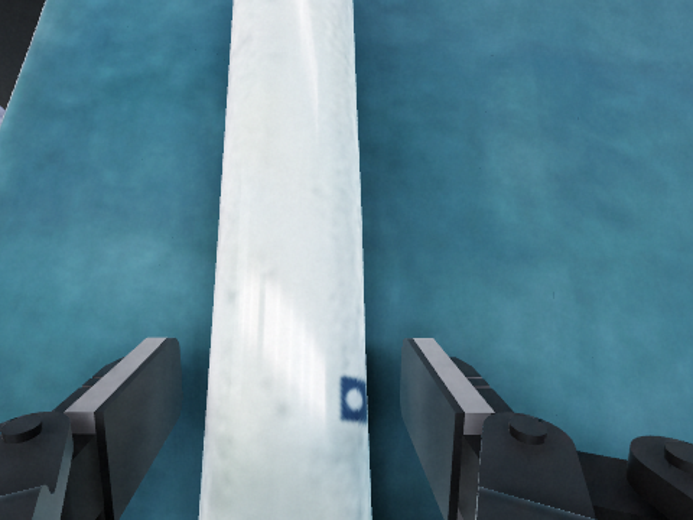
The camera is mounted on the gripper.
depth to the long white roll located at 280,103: 9.8 cm
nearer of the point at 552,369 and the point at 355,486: the point at 355,486
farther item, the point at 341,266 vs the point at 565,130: the point at 565,130
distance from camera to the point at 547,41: 15.9 cm
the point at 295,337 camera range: 8.4 cm
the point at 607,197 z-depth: 14.3 cm
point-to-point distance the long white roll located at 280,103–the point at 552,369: 10.9 cm
